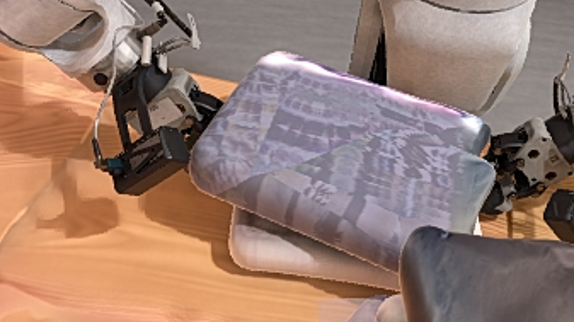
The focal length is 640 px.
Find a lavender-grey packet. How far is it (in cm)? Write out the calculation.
Location: (332, 161)
Edges: (223, 105), (478, 212)
Apparent size = √((478 − 223)² + (212 − 105)²) = 277 px
Real size ≈ 26.9 cm
Depth = focal length × real size / apparent size = 640 × 26.9 / 277 = 62.2 cm
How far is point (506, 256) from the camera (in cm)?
44.0
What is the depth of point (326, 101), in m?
0.677
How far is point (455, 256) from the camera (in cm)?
43.0
